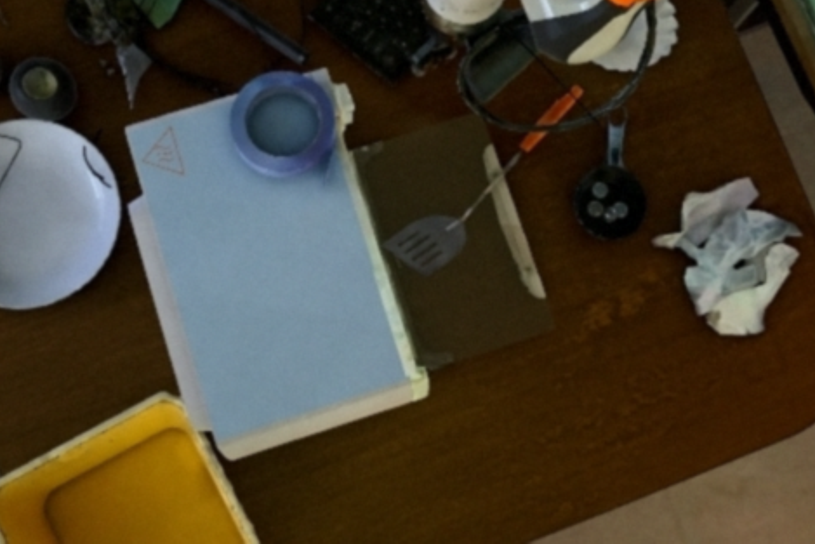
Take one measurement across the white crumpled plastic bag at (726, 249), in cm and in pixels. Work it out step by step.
Physical size ≈ 15.3 cm
Opposite edges: (682, 205), (773, 296)
Size in the image = sqrt((773 - 682)^2 + (296 - 205)^2) = 129 px
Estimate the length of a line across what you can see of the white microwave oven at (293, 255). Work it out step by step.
Physical size ≈ 43.7 cm
Opposite edges: (154, 301), (507, 187)
Size in the image = sqrt((507 - 154)^2 + (301 - 187)^2) = 371 px
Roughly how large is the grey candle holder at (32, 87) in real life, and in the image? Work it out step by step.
Physical size ≈ 7.7 cm
Opposite edges: (8, 89), (76, 89)
Size in the image = 76 - 8 = 68 px
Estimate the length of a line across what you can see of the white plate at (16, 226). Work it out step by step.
Physical size ≈ 22.4 cm
Opposite edges: (23, 119), (23, 309)
Size in the image = 309 - 119 = 190 px
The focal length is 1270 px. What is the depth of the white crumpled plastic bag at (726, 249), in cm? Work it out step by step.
Depth = focal length * physical size / size in the image = 1270 * 15.3 / 129 = 150.6 cm
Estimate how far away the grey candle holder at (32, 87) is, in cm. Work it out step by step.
Depth = focal length * physical size / size in the image = 1270 * 7.7 / 68 = 143.8 cm
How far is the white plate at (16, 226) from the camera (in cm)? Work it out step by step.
Depth = focal length * physical size / size in the image = 1270 * 22.4 / 190 = 149.7 cm
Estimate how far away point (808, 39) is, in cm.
164.2
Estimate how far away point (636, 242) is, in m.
1.537
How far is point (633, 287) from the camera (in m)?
1.526
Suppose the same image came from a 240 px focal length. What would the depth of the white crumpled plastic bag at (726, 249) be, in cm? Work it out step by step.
Depth = focal length * physical size / size in the image = 240 * 15.3 / 129 = 28.5 cm
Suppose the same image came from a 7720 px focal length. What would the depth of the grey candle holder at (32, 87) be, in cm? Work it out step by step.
Depth = focal length * physical size / size in the image = 7720 * 7.7 / 68 = 874.2 cm
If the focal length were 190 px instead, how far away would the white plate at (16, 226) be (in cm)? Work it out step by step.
Depth = focal length * physical size / size in the image = 190 * 22.4 / 190 = 22.4 cm
